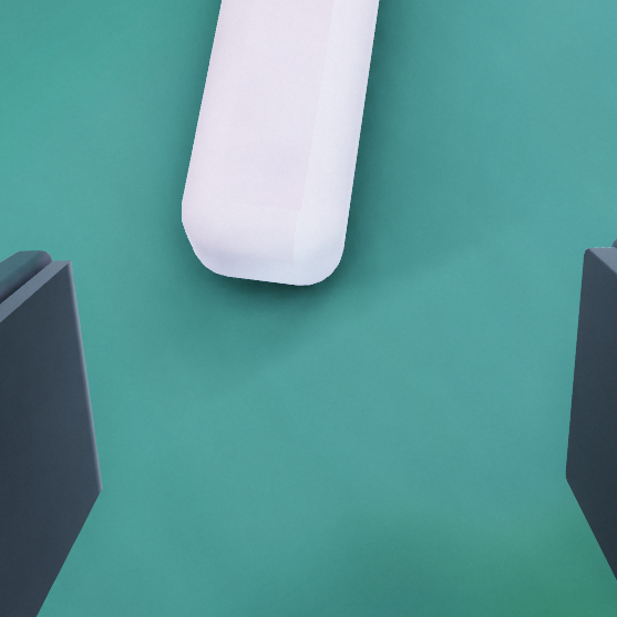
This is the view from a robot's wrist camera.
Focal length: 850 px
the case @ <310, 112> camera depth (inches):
6.1
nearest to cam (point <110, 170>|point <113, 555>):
point <113, 555>
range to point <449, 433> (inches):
6.4
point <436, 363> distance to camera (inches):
6.5
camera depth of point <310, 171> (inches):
6.0
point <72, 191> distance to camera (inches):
7.1
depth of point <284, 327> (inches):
6.7
